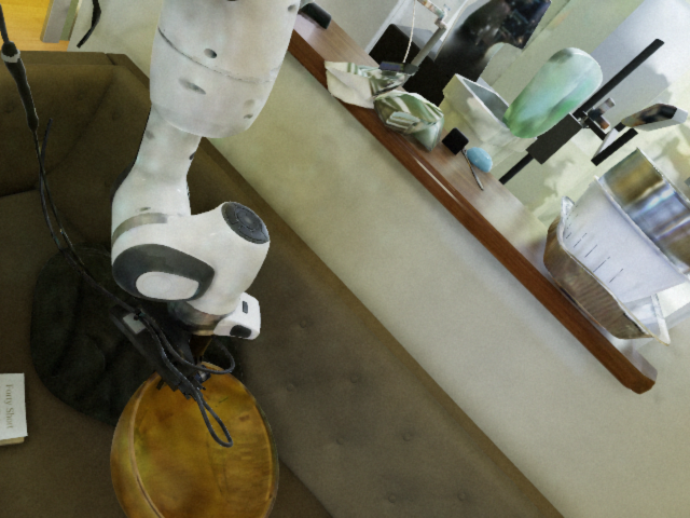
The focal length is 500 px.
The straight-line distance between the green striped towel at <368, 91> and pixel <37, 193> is 81.1 cm.
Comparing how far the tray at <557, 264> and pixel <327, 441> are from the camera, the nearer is the tray at <557, 264>.
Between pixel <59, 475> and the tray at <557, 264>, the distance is 91.9 cm.
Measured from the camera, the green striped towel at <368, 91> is 92.8 cm away.
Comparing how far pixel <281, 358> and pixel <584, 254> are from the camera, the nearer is pixel <584, 254>.
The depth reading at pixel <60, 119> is 105.5 cm.
